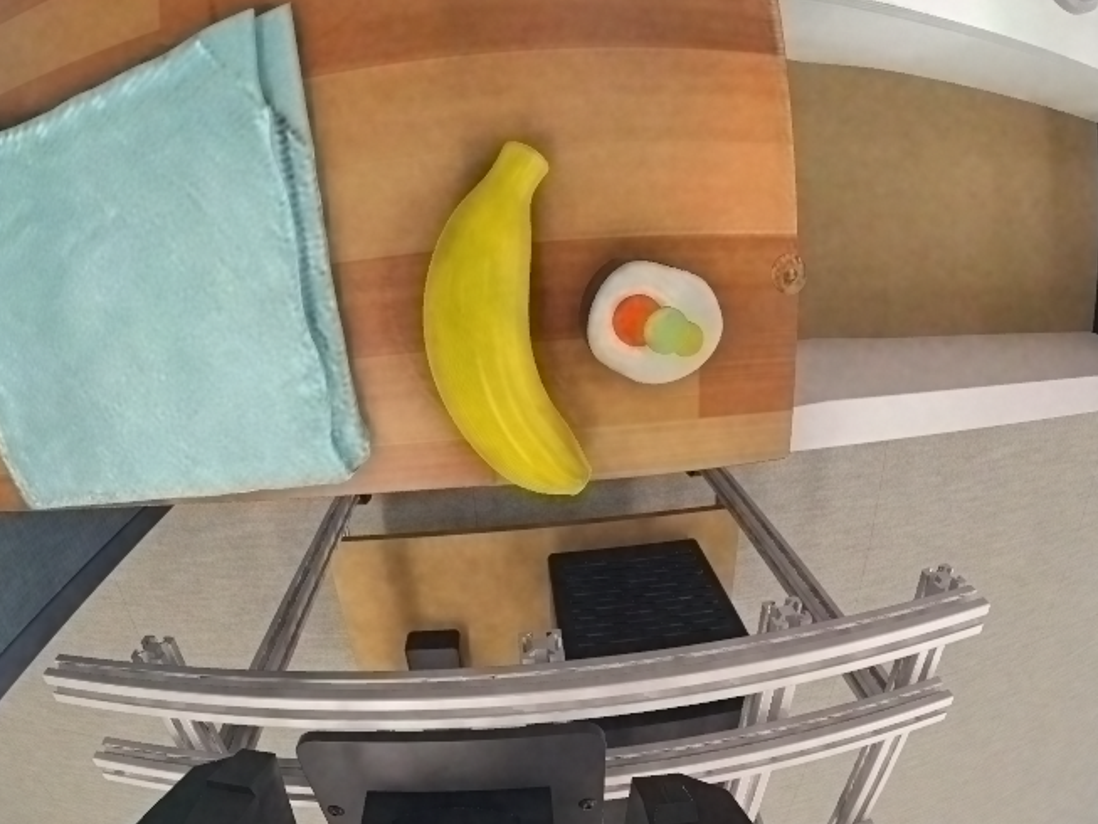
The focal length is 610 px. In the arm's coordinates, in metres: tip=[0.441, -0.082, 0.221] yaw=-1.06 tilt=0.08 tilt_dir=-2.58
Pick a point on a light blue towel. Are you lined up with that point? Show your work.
Light blue towel: at (199, 283)
Going straight down, the gripper lands at: (475, 465)
Gap right in the image ≈ -0.083 m
Gap up in the image ≈ 0.064 m
Image right, in the arm's axes = (cos(yaw), sin(yaw)) = (cos(-1.06), sin(-1.06)) = (0.489, -0.872)
Image up, in the arm's axes = (-sin(yaw), cos(yaw)) = (0.872, 0.489)
Move = gap right × image right + gap up × image up = -0.083 × (0.489, -0.872) + 0.064 × (0.872, 0.489) = (0.015, 0.104) m
New position = tip + move = (0.441, -0.082) + (0.015, 0.104) = (0.456, 0.022) m
Length of the move = √(0.015² + 0.104²) = 0.105 m
Lined up (within 0.02 m)? 0.105 ≥ 0.02, so no
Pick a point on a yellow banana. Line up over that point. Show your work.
Yellow banana: at (488, 311)
Going straight down, the gripper lands at: (475, 465)
Gap right in the image ≈ 0.004 m
Gap up in the image ≈ 0.055 m
Image right, in the arm's axes = (cos(yaw), sin(yaw)) = (cos(-1.06), sin(-1.06)) = (0.489, -0.872)
Image up, in the arm's axes = (-sin(yaw), cos(yaw)) = (0.872, 0.489)
Move = gap right × image right + gap up × image up = 0.004 × (0.489, -0.872) + 0.055 × (0.872, 0.489) = (0.050, 0.023) m
New position = tip + move = (0.441, -0.082) + (0.050, 0.023) = (0.491, -0.059) m
Length of the move = √(0.050² + 0.023²) = 0.055 m
Lined up before the move (within 0.02 m)? 0.055 ≥ 0.02, so no
